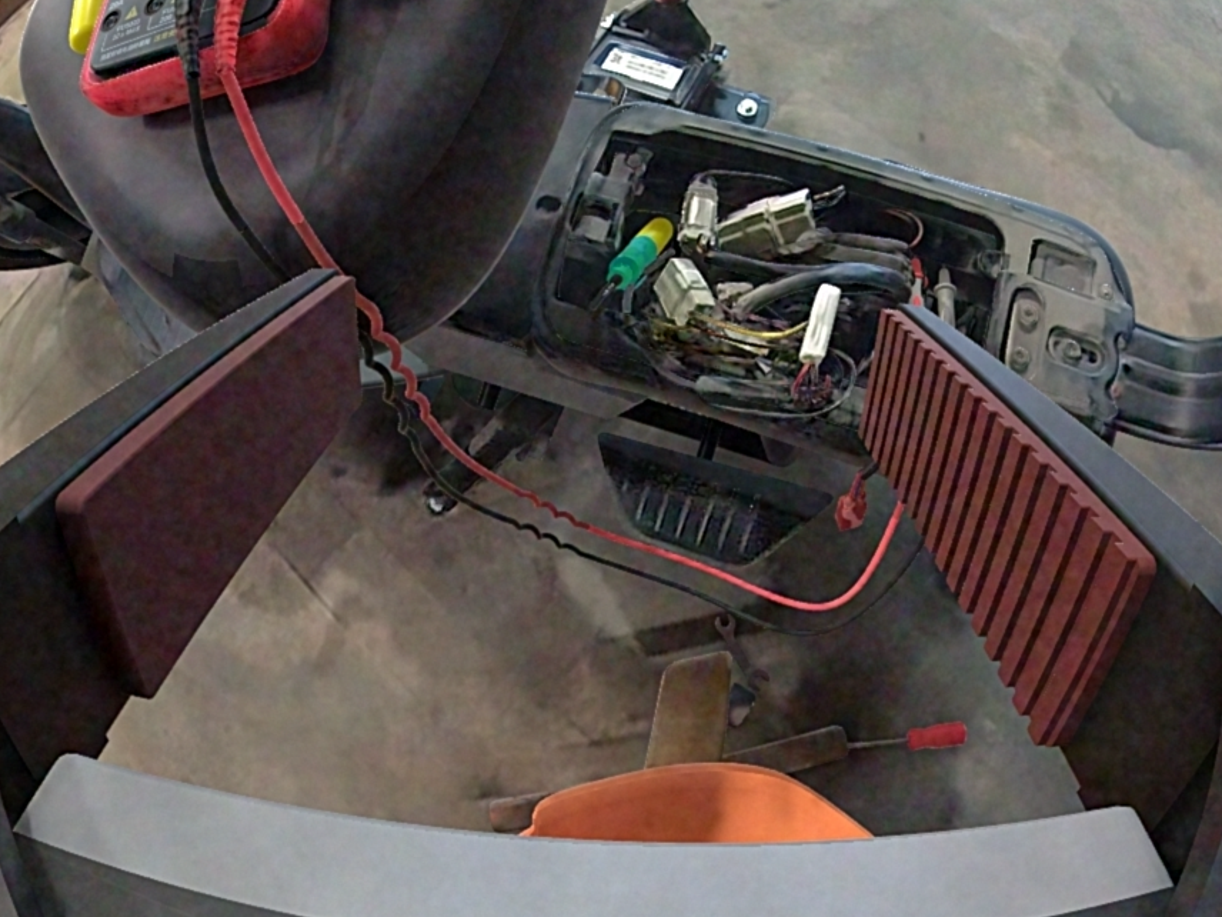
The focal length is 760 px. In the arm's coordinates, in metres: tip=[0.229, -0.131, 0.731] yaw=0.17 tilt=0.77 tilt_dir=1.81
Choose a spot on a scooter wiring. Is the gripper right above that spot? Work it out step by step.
Scooter wiring: pixel (738, 374)
Where the gripper would land: (635, 633)
Error right in the image ≈ 0.050 m
Error up in the image ≈ 0.096 m
Image right, in the arm's axes = (cos(yaw), sin(yaw)) = (cos(0.17), sin(0.17)) = (0.986, 0.169)
Image up, in the arm's axes = (-sin(yaw), cos(yaw)) = (-0.169, 0.986)
Move = error right · image right + error up · image up = 0.050 · (0.986, 0.169) + 0.096 · (-0.169, 0.986) = (0.033, 0.103) m
New position = tip + move = (0.229, -0.131) + (0.033, 0.103) = (0.262, -0.028) m
Length of the move = √(0.033² + 0.103²) = 0.108 m
Lined up (within 0.02 m)? 0.108 ≥ 0.02, so no
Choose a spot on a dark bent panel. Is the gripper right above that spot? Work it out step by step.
Dark bent panel: pixel (1188, 393)
Where the gripper would land: (635, 633)
Error right in the image ≈ 0.291 m
Error up in the image ≈ 0.083 m
Image right, in the arm's axes = (cos(yaw), sin(yaw)) = (cos(0.17), sin(0.17)) = (0.986, 0.169)
Image up, in the arm's axes = (-sin(yaw), cos(yaw)) = (-0.169, 0.986)
Move = error right · image right + error up · image up = 0.291 · (0.986, 0.169) + 0.083 · (-0.169, 0.986) = (0.273, 0.131) m
New position = tip + move = (0.229, -0.131) + (0.273, 0.131) = (0.502, 0.000) m
Length of the move = √(0.273² + 0.131²) = 0.303 m
Lined up (within 0.02 m)? 0.303 ≥ 0.02, so no
